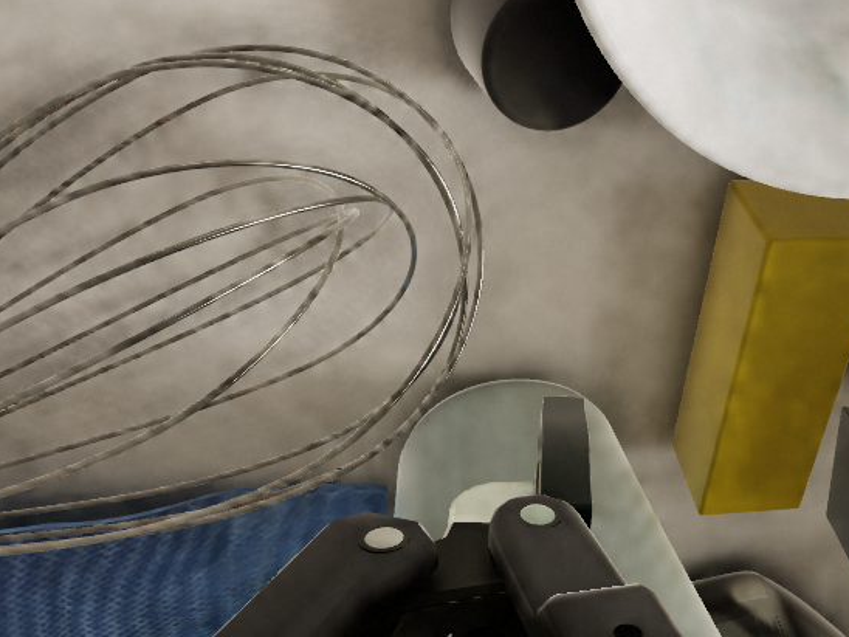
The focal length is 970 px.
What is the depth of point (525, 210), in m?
0.217
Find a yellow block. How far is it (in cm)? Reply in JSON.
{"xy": [763, 392], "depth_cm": 22.5}
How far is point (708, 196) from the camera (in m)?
0.224
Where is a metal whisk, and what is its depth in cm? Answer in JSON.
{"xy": [56, 103], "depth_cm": 15.5}
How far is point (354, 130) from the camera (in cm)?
19.9
